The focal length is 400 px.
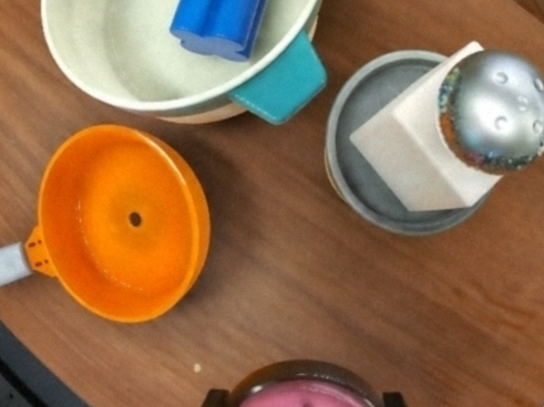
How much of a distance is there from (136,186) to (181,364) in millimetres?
97

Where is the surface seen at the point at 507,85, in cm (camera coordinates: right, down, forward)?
(4.1, -2.0, 6.0)

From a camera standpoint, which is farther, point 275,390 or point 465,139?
point 275,390

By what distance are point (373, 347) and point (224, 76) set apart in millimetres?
156

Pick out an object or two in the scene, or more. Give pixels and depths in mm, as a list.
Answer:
- orange pot (126, 218): 196 mm
- white block (484, 110): 62 mm

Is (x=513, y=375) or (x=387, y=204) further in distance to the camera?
(x=513, y=375)

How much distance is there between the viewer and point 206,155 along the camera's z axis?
19.7 centimetres

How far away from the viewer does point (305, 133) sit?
0.630 ft

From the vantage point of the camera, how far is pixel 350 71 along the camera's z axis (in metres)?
0.188

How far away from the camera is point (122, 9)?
195 mm

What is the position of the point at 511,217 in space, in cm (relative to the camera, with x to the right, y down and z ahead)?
(12.3, 1.1, 18.4)

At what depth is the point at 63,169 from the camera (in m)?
0.185

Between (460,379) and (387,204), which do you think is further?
(460,379)

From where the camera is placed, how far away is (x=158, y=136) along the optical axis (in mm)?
199

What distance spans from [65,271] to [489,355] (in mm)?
223

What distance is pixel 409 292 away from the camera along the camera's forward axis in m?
0.191

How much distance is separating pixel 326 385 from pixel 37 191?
19.0cm

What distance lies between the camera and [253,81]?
136mm
